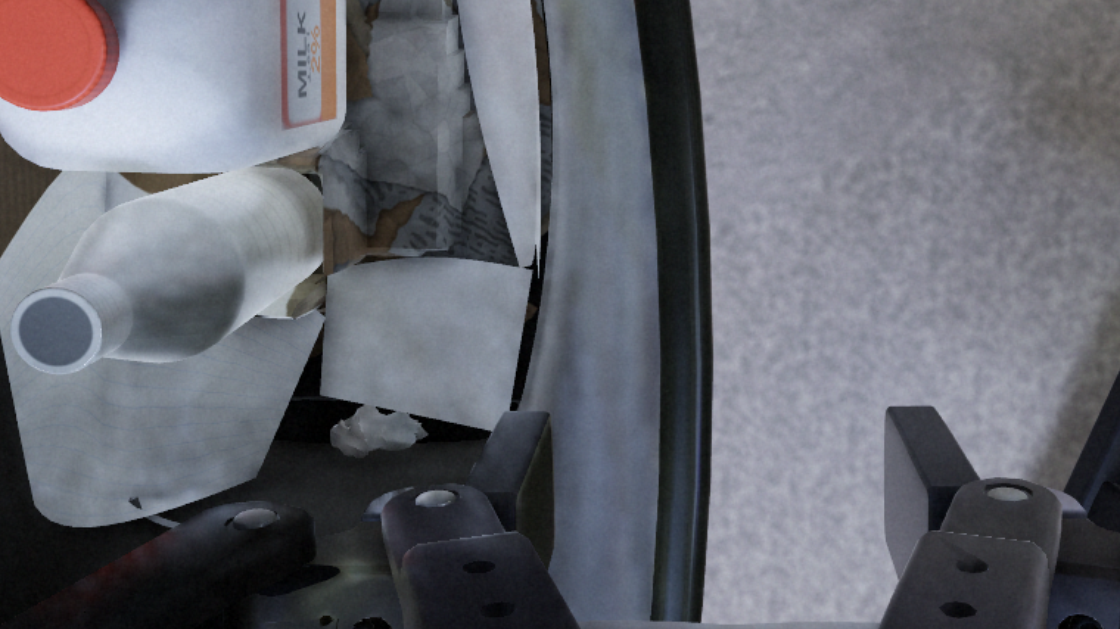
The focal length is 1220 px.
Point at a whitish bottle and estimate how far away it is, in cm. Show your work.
Location: (199, 258)
Edges: (145, 196), (193, 356)
Size in pixels = sqrt((193 - 145)^2 + (356 - 196)^2) = 167 px
Real size: about 6.3 cm
Distance = focal length * real size / size in pixels = 1220 * 6.3 / 167 = 46.0 cm
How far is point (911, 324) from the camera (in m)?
0.792
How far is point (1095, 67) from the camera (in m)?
0.783
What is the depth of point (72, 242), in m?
0.514
